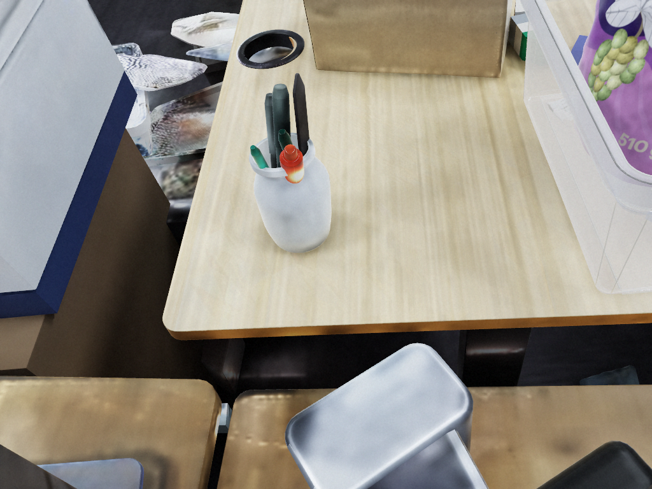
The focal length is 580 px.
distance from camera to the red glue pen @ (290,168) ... 19 inches
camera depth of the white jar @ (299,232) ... 21 inches
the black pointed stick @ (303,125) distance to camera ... 19 inches
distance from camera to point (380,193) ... 24 inches
